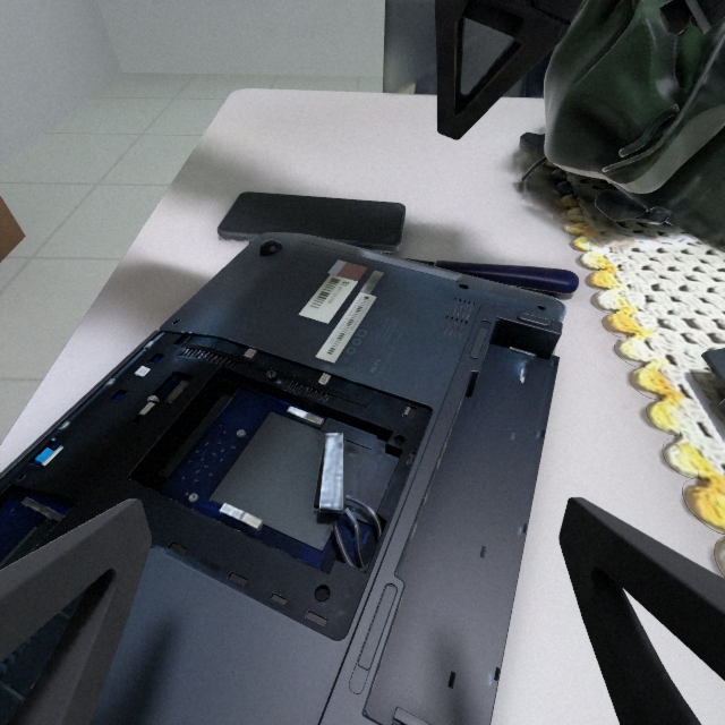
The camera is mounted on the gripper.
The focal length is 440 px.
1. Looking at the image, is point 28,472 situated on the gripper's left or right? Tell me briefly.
Should be left.
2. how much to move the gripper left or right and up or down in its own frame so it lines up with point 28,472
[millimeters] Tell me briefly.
You'd move 161 mm left and 63 mm down.
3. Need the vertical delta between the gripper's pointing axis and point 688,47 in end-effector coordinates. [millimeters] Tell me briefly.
Jog 142 mm up.
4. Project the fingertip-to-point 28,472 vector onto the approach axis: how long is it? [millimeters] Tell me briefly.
Around 93 mm forward.
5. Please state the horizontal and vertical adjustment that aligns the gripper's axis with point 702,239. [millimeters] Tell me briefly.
Translate 303 mm right and 7 mm up.
